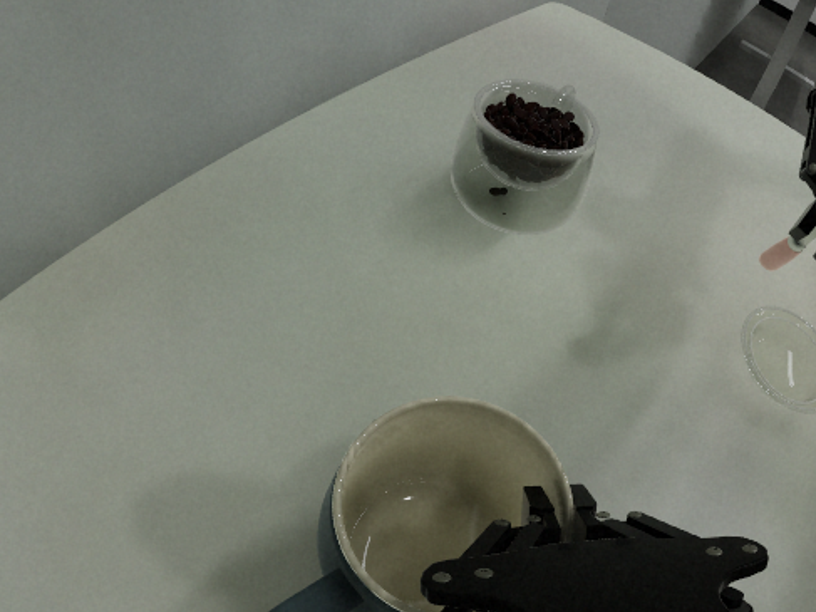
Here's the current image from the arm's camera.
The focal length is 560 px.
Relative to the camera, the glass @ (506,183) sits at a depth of 36.7 centimetres.
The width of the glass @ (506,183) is 9.8 centimetres.
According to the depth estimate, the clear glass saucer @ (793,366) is 35.9 centimetres from the camera.
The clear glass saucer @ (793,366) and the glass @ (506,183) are 26.0 centimetres apart.
